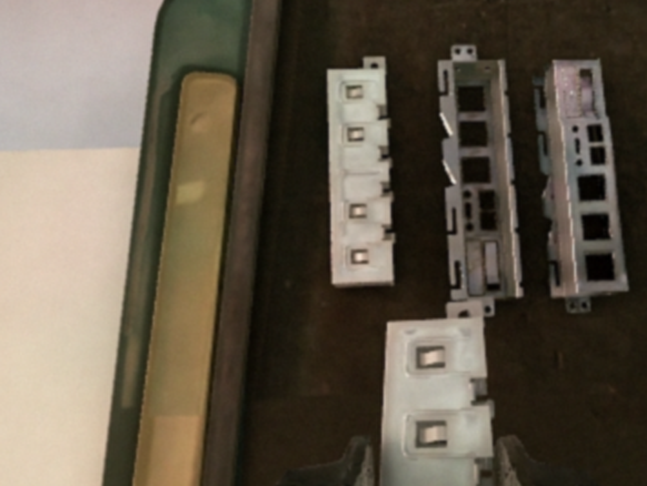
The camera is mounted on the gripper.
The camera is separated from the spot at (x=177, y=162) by 0.286 m.
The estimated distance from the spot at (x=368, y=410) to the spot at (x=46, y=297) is 0.205 m.
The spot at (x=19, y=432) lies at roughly 0.319 m from the camera.
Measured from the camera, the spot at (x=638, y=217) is 0.252 m away.
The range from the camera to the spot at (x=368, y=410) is 0.253 m.
